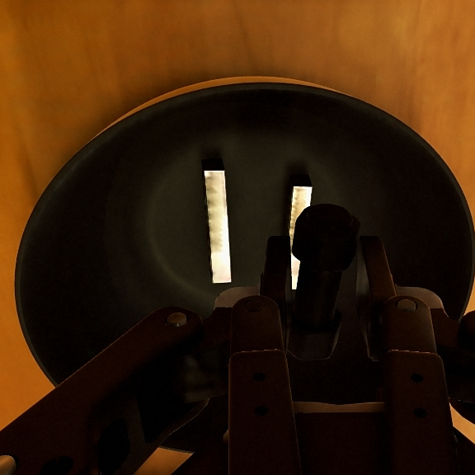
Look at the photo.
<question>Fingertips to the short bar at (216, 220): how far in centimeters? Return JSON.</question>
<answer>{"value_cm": 7.6}</answer>
